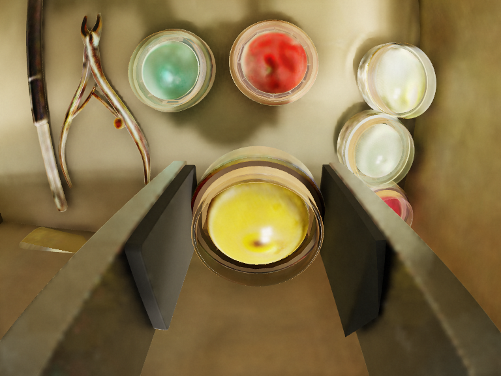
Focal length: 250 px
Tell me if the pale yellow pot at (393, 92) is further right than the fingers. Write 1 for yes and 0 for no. 1
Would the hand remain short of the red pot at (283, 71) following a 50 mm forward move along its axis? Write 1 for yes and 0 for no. 0
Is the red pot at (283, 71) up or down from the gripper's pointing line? up
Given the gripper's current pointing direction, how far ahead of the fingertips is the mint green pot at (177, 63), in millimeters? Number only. 37
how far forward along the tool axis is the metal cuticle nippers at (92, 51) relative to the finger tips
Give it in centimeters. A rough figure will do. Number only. 5
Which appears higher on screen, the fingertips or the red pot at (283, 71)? the red pot at (283, 71)
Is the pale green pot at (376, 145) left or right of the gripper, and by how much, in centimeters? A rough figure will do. right 6
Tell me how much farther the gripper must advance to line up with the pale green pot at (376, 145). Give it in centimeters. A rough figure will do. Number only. 4
